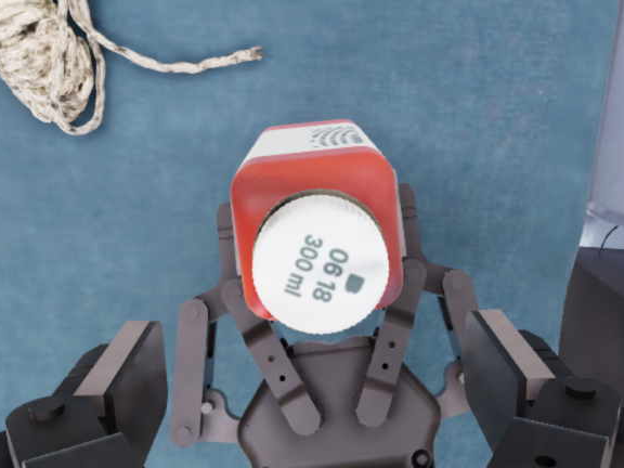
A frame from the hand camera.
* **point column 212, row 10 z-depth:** 39.5 cm
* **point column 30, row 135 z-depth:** 41.1 cm
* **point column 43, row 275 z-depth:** 43.2 cm
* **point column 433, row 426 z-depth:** 27.1 cm
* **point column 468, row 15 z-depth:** 39.6 cm
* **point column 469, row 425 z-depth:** 46.2 cm
